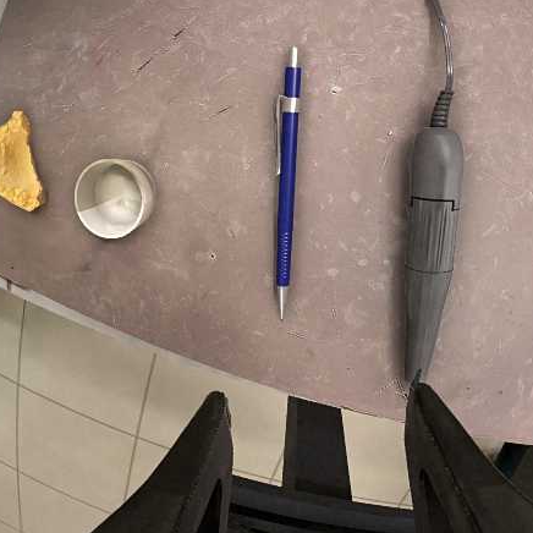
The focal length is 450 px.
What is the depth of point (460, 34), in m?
0.247
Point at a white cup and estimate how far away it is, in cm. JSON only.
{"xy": [97, 208], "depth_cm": 25.4}
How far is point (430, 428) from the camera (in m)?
0.077
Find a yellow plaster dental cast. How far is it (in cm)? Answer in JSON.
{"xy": [6, 159], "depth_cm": 24.3}
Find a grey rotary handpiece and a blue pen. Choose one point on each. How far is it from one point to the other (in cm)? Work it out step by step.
Grey rotary handpiece: pixel (421, 318), depth ≈ 24.8 cm
Blue pen: pixel (291, 83), depth ≈ 24.1 cm
Difference across the image ≈ 15.1 cm
Depth difference = 24.8 − 24.1 = 0.7 cm
Straight-line distance = √(difference across the image² + depth difference²) = √(15.1² + 0.7²) = 15.1 cm
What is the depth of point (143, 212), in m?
0.237
